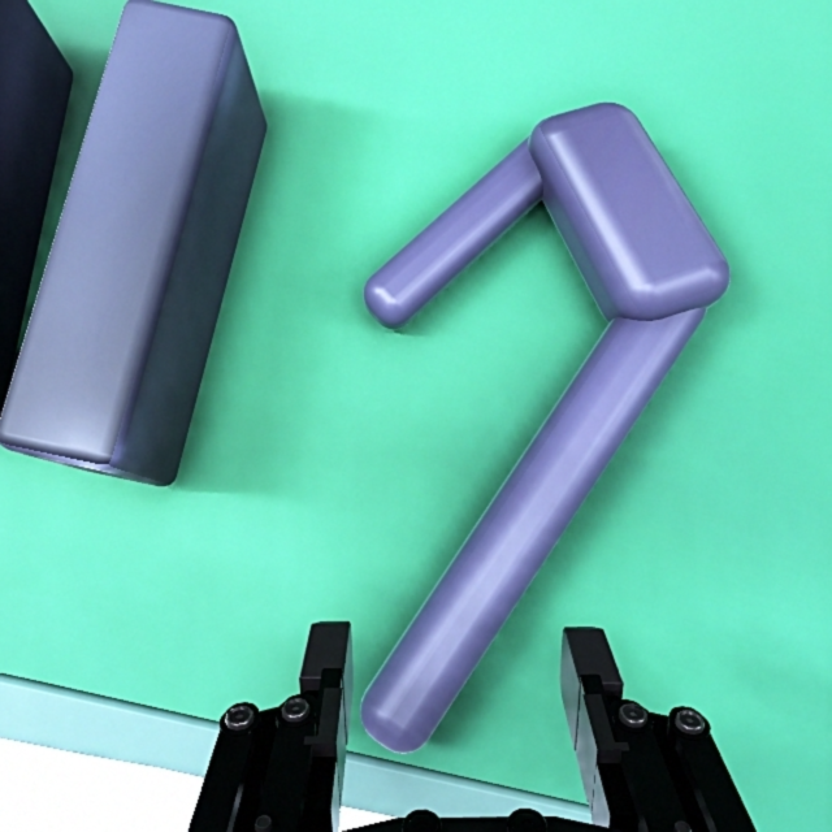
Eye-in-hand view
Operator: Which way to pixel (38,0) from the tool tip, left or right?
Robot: left
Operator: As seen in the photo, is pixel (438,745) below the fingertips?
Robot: yes
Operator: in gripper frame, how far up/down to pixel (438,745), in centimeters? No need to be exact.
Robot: 9 centimeters down
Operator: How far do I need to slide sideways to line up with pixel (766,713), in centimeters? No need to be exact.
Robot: 11 centimeters to the right
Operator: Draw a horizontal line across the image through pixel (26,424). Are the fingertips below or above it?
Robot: below
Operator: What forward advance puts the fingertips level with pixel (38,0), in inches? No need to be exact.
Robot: 8 inches
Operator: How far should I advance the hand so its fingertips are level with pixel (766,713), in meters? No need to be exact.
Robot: 0.07 meters
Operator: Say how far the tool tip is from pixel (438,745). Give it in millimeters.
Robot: 107 millimeters
